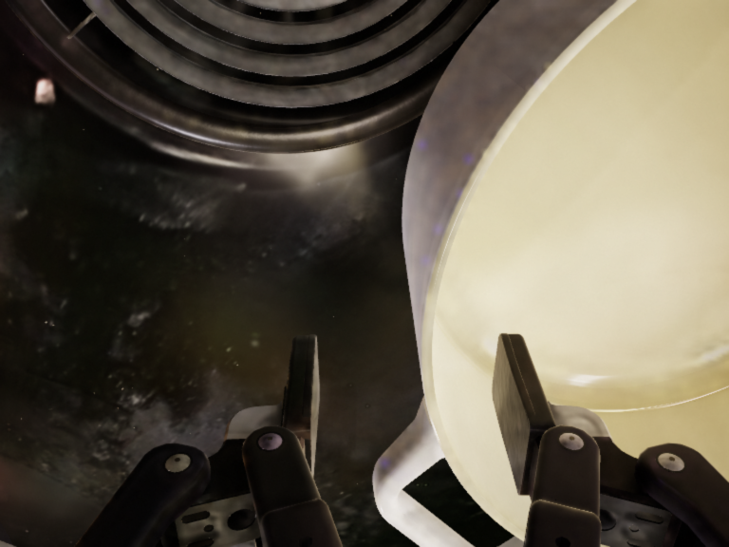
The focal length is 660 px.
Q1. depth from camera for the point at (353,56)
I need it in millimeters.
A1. 254 mm

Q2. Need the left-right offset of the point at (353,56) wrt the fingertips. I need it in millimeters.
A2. 16 mm to the left

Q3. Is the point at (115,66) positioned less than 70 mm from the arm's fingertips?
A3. No

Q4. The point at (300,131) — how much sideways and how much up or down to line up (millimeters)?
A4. 38 mm to the left, then 29 mm up

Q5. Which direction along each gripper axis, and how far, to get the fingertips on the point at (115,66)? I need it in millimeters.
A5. 108 mm to the left, then 56 mm up, then 112 mm forward

